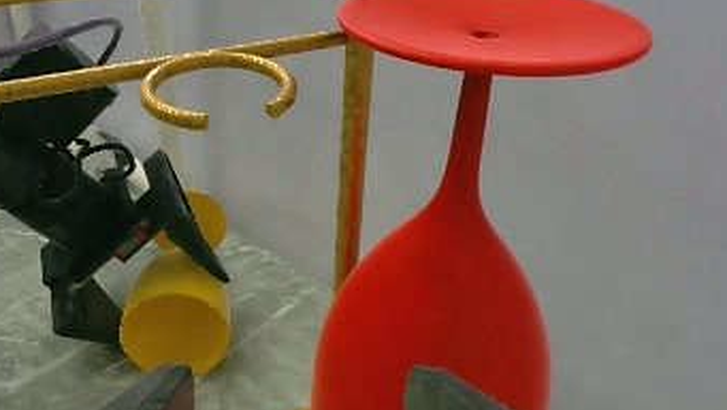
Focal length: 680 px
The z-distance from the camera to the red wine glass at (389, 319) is 20 cm.
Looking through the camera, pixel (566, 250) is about 44 cm away.
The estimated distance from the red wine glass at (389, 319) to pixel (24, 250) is 57 cm.
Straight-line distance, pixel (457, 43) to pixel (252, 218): 54 cm.
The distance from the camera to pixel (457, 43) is 17 cm.
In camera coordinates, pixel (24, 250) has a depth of 65 cm.
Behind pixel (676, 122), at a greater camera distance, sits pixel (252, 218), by 32 cm.
